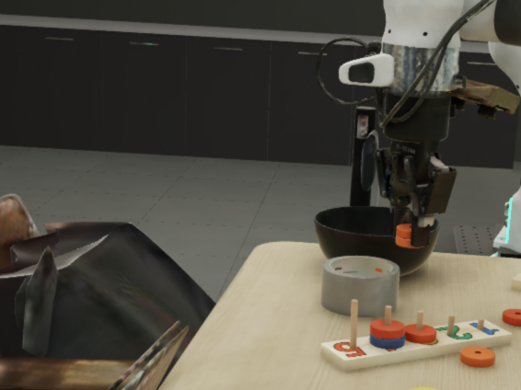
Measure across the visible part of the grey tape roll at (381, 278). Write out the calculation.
Physical size ≈ 9.1 cm
Edge pixels: (321, 284), (398, 288)
Apparent size = √((398 − 321)² + (288 − 284)²) = 77 px
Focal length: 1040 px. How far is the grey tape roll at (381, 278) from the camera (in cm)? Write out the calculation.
Depth = focal length × physical size / apparent size = 1040 × 9.1 / 77 = 122.9 cm
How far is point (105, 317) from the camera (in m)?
1.454
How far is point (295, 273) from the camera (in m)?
1.368
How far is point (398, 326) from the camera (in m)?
1.088
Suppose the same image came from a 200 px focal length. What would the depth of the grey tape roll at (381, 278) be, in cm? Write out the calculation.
Depth = focal length × physical size / apparent size = 200 × 9.1 / 77 = 23.6 cm
